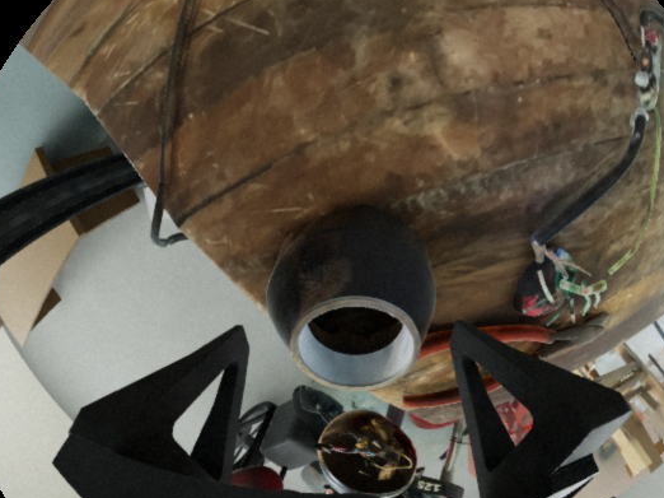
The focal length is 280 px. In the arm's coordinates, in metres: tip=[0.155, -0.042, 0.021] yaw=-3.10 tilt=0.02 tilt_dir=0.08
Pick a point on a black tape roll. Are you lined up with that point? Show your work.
Black tape roll: pixel (344, 256)
Where the gripper would land: (349, 283)
Gap right in the picture ~ -0.002 m
Gap up in the picture ~ 0.034 m
Picture right, in the arm's axes = (cos(yaw), sin(yaw)) = (cos(-3.10), sin(-3.10)) = (-0.999, -0.042)
Picture up, in the arm's axes = (-sin(yaw), cos(yaw)) = (0.042, -0.999)
Move = gap right * picture right + gap up * picture up = -0.002 * (-0.999, -0.042) + 0.034 * (0.042, -0.999) = (0.003, -0.034) m
Goal = tip + move = (0.155, -0.042) + (0.003, -0.034) = (0.158, -0.076) m
Distance to move = sqrt(0.003**2 + (-0.034)**2) = 0.034 m
Lined up (within 0.02 m)? 0.034 >= 0.02, so no
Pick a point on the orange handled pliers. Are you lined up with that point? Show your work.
Orange handled pliers: pixel (542, 335)
Where the gripper would land: (349, 283)
Gap right in the picture ~ 0.131 m
Gap up in the picture ~ -0.036 m
Picture right, in the arm's axes = (cos(yaw), sin(yaw)) = (cos(-3.10), sin(-3.10)) = (-0.999, -0.042)
Picture up, in the arm's axes = (-sin(yaw), cos(yaw)) = (0.042, -0.999)
Move = gap right * picture right + gap up * picture up = 0.131 * (-0.999, -0.042) + (-0.036) * (0.042, -0.999) = (-0.132, 0.030) m
Goal = tip + move = (0.155, -0.042) + (-0.132, 0.030) = (0.023, -0.012) m
Distance to move = sqrt((-0.132)**2 + 0.030**2) = 0.135 m
Lined up (within 0.02 m)? 0.135 >= 0.02, so no
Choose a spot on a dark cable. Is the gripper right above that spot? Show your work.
Dark cable: pixel (160, 196)
Where the gripper would land: (349, 283)
Gap right in the picture ~ -0.095 m
Gap up in the picture ~ 0.057 m
Picture right, in the arm's axes = (cos(yaw), sin(yaw)) = (cos(-3.10), sin(-3.10)) = (-0.999, -0.042)
Picture up, in the arm's axes = (-sin(yaw), cos(yaw)) = (0.042, -0.999)
Move = gap right * picture right + gap up * picture up = -0.095 * (-0.999, -0.042) + 0.057 * (0.042, -0.999) = (0.097, -0.053) m
Goal = tip + move = (0.155, -0.042) + (0.097, -0.053) = (0.252, -0.095) m
Distance to move = sqrt(0.097**2 + (-0.053)**2) = 0.111 m
Lined up (within 0.02 m)? 0.111 >= 0.02, so no
